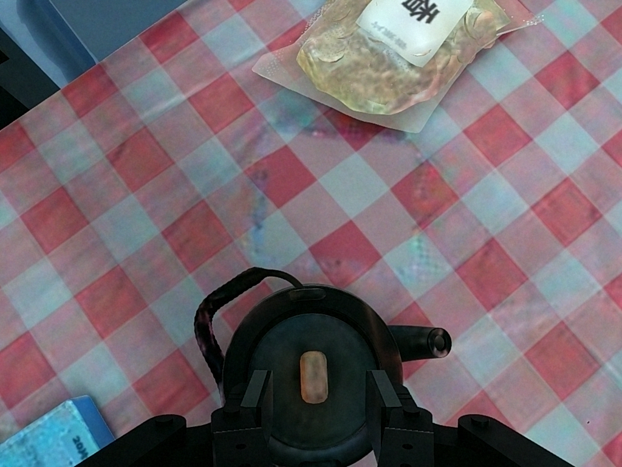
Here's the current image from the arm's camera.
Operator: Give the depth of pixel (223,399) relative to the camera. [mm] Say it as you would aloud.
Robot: two hundred thirty-two millimetres
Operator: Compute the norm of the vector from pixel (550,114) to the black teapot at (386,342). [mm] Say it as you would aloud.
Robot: one hundred ninety-six millimetres
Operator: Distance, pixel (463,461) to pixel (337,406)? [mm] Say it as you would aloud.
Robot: eighty-nine millimetres
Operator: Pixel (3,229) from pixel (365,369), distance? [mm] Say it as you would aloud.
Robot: two hundred thirty-three millimetres
